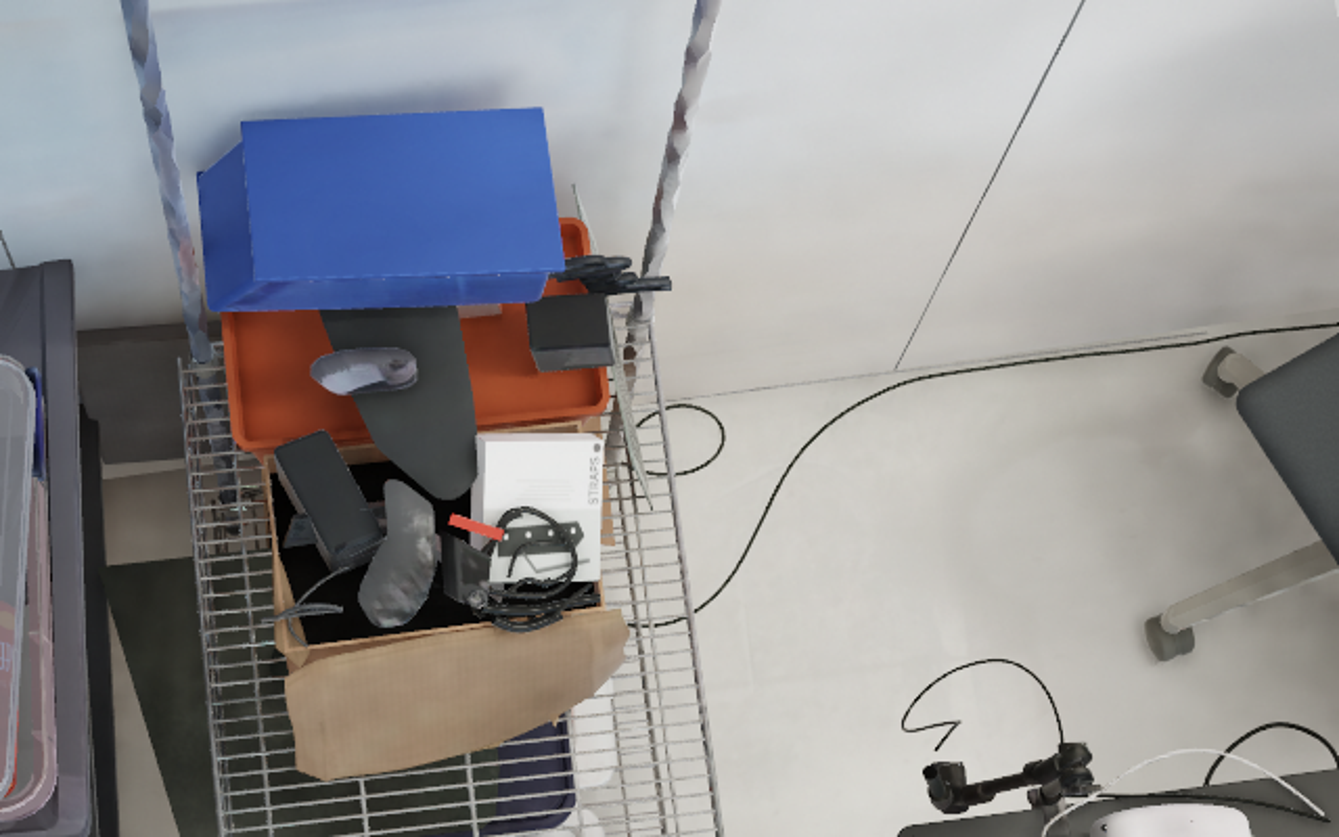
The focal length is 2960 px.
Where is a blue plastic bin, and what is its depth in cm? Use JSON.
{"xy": [377, 204], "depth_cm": 287.7}
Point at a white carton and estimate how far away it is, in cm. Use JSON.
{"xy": [549, 482], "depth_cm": 303.4}
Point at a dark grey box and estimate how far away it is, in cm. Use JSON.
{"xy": [578, 323], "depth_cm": 307.0}
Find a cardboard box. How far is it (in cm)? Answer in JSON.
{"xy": [360, 683], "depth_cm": 305.5}
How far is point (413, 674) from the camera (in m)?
3.071
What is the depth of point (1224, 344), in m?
4.219
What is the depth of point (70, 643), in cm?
307.1
